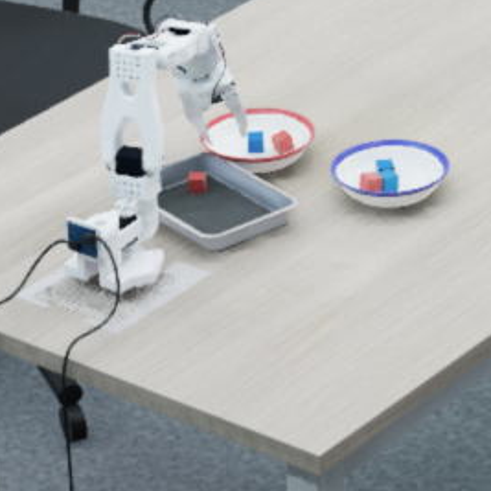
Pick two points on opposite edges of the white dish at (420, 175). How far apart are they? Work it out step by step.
Physical size ≈ 13.6 cm
Edge pixels: (331, 173), (446, 173)
Size in pixels = 446 − 331 = 115 px
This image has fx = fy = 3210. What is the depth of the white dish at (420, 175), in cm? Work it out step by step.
Distance from the camera = focal length × physical size / size in pixels = 3210 × 13.6 / 115 = 379.6 cm
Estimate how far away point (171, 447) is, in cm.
472.8
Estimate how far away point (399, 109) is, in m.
4.027
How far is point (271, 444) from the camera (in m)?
3.338
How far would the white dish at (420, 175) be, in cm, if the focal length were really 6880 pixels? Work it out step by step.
Distance from the camera = focal length × physical size / size in pixels = 6880 × 13.6 / 115 = 813.6 cm
